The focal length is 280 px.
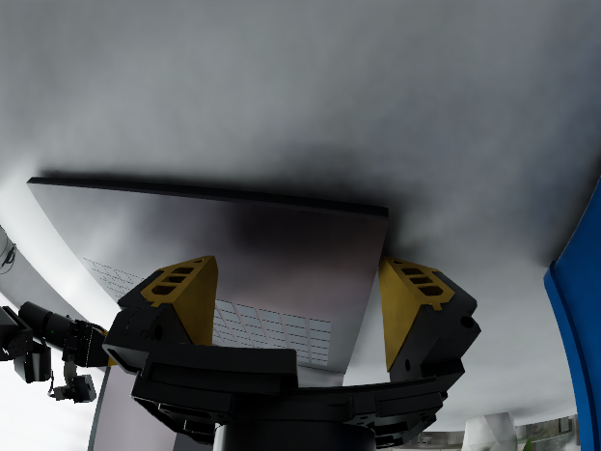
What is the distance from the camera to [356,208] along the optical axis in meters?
0.132

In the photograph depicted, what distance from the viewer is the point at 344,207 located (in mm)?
132

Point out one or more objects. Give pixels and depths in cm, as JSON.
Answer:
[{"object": "green plant", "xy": [485, 445], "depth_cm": 39.1}]

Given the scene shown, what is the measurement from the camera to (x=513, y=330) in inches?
7.16

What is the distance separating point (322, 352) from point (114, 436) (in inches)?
13.72

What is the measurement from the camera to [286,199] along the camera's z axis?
138mm

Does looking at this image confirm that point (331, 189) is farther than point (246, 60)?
Yes

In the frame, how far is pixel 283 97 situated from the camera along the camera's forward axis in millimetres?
105

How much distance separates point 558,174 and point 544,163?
12mm

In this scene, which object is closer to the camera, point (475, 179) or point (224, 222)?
point (475, 179)

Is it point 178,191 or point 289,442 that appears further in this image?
point 178,191

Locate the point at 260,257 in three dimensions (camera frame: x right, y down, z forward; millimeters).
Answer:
(-24, 19, 165)

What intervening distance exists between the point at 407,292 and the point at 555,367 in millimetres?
363

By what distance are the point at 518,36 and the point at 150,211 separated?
211 millimetres

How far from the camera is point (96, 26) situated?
8.9 centimetres

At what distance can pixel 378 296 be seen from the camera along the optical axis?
0.186 m

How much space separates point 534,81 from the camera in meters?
0.069

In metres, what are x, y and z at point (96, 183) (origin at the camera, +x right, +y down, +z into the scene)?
(-0.150, -0.032, 0.163)
